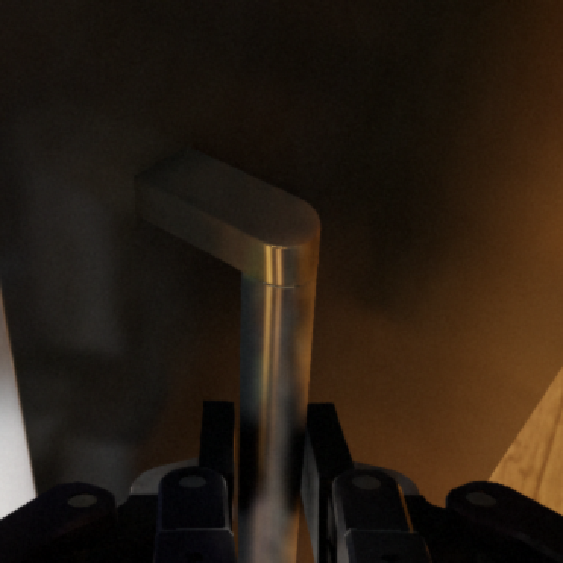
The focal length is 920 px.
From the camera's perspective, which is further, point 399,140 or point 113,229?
point 399,140

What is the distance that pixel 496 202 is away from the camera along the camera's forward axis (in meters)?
0.360

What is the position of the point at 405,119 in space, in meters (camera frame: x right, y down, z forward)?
(0.034, -0.045, 0.252)

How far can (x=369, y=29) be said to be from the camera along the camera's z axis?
212 millimetres

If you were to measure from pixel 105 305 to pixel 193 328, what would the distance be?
3.4 cm

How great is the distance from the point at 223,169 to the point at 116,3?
3.8 centimetres

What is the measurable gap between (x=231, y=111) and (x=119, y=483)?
8.3 centimetres

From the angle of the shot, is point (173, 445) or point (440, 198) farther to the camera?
point (440, 198)

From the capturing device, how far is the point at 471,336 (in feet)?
1.339

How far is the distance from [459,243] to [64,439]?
200 mm

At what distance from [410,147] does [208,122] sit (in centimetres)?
10.4

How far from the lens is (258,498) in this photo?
0.619 ft

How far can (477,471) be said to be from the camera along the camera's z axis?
0.540 m

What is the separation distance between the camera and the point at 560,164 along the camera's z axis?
1.391 feet

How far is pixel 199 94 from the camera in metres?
0.166

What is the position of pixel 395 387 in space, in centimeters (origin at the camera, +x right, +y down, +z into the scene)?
(4.1, 3.8, 34.3)

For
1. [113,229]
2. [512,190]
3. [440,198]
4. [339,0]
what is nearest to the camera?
[113,229]

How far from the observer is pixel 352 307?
275 mm

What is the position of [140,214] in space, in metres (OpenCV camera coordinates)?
(-0.025, -0.012, 0.164)

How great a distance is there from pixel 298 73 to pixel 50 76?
2.86 inches

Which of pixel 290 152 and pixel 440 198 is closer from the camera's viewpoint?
pixel 290 152

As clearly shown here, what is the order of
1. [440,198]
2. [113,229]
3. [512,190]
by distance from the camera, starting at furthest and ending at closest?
[512,190]
[440,198]
[113,229]

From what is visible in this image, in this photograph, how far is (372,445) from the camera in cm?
34.8
